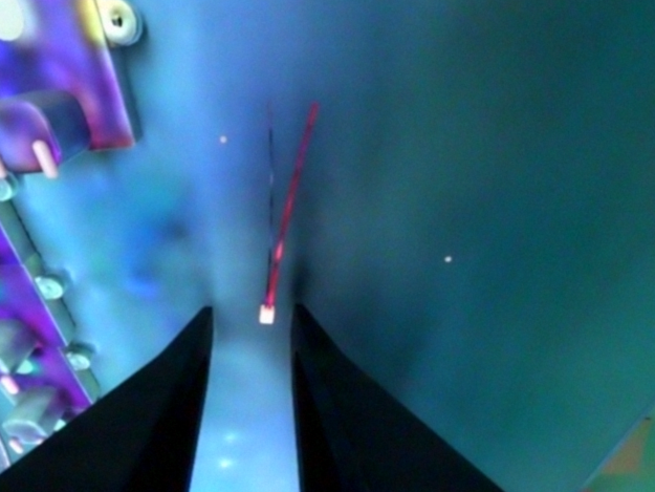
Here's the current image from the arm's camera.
The distance from the camera to the purple module located at (x=72, y=91) is 6.7 centimeters.
A straight line from pixel (x=201, y=266) to the purple module located at (x=72, y=91) would be 6.0 centimeters long.
Of pixel (x=201, y=266) and pixel (x=591, y=349), the more remote from the camera is pixel (x=591, y=349).
The distance from the camera to pixel (x=62, y=281) is 9.5 centimeters.
